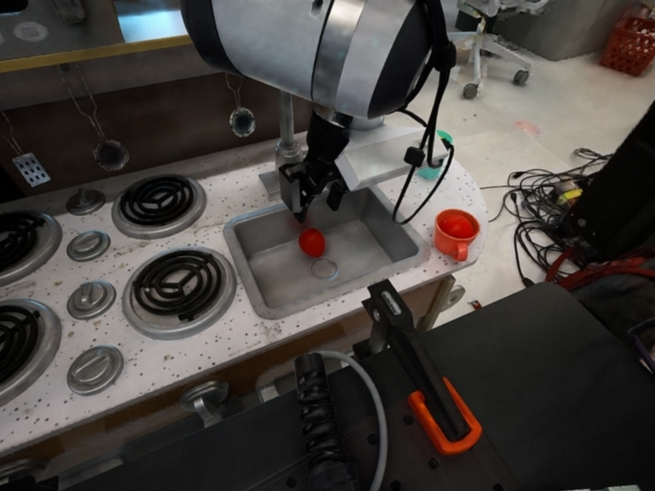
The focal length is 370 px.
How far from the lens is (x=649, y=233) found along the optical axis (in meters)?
1.048

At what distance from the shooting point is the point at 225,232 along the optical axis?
0.523m

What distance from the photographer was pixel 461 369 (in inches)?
10.08

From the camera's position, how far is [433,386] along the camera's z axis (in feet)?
0.696

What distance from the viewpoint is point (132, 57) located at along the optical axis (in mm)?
477

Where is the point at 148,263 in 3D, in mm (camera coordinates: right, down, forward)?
(-229, 23, 471)

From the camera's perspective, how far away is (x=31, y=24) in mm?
313

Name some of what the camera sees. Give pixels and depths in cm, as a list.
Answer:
- hanging skimmer (107, 153): 51.2 cm
- stove knob (89, 370): 37.8 cm
- hanging spatula (26, 158): 47.6 cm
- red cup (448, 244): 48.5 cm
- chair (496, 6): 169.7 cm

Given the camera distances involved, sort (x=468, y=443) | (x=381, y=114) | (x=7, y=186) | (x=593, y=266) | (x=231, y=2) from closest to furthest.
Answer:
(x=468, y=443)
(x=231, y=2)
(x=381, y=114)
(x=7, y=186)
(x=593, y=266)

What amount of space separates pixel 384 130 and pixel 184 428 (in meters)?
0.444

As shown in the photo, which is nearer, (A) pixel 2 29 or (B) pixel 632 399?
(B) pixel 632 399

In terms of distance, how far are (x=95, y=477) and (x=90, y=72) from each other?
46.9 centimetres

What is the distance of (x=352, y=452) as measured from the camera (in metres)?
0.210

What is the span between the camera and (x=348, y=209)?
24.18 inches

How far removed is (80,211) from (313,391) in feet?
1.660

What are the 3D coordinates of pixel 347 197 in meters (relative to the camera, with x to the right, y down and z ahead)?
(0.032, -0.078, 0.597)

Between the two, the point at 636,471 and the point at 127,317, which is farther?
the point at 127,317

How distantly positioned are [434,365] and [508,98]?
2158mm
